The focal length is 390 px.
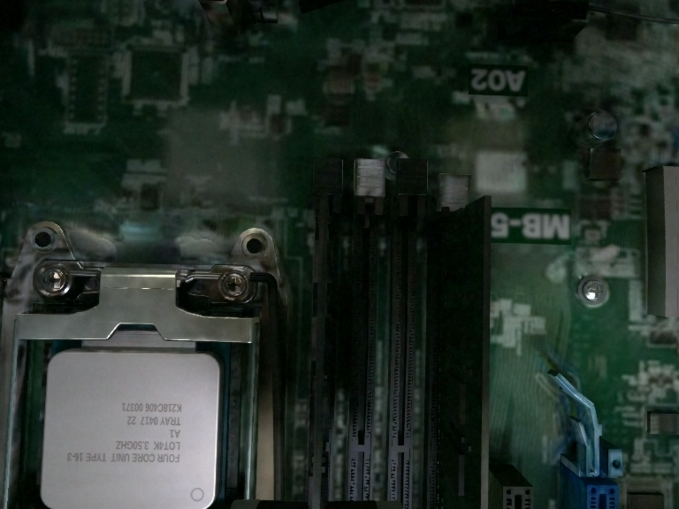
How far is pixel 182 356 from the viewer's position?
0.322ft

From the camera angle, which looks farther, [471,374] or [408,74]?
[408,74]

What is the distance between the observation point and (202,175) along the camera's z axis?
109 millimetres

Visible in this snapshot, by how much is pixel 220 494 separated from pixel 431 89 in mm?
122

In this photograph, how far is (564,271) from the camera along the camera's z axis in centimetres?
11.0

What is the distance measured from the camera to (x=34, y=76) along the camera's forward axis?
0.11 meters

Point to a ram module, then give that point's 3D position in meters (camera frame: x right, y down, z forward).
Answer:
(318, 497), at (-0.003, 0.040, 0.065)

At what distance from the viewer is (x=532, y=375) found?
0.11 m

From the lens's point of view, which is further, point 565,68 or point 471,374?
point 565,68

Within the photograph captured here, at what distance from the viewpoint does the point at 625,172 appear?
0.367ft

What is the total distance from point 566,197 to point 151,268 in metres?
0.12

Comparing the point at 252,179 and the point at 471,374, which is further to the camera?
the point at 252,179

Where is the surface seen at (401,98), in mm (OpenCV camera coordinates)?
(18, -44, 111)

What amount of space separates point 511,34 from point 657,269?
76mm

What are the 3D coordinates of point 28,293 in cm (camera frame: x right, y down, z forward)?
(-8.2, 1.0, 10.4)

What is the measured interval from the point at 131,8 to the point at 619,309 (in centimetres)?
16.0

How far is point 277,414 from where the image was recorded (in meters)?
0.10

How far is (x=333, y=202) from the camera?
0.10 m
